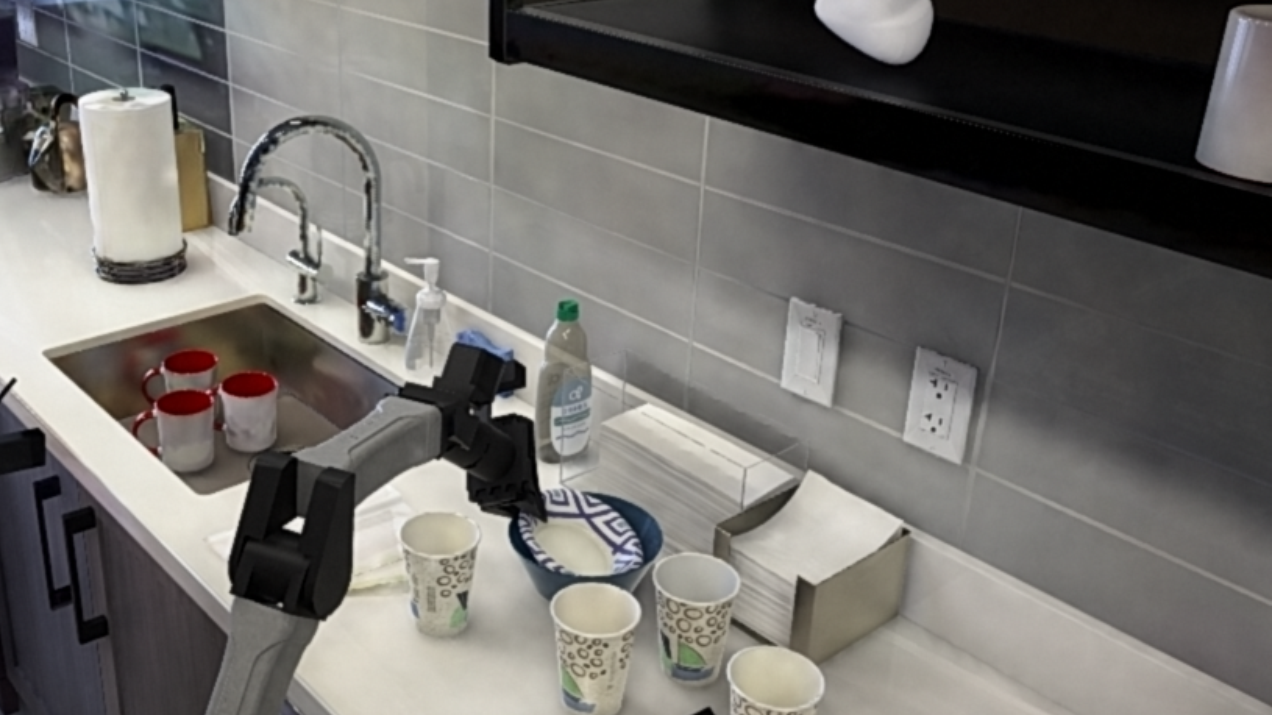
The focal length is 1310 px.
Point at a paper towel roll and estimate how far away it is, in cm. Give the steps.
Location: (116, 128)
Opposite edges: (87, 190), (177, 182)
Apparent size = sqrt((177 - 87)^2 + (190 - 182)^2) = 90 px
True size: about 15.7 cm
Depth = focal length * true size / apparent size = 1310 * 15.7 / 90 = 228.5 cm
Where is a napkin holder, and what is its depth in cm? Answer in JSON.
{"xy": [842, 620], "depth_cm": 138.3}
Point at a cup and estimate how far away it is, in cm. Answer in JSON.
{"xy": [790, 689], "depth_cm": 123.2}
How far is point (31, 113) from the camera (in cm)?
291.8
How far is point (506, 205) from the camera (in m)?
1.892
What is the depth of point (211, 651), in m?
1.619
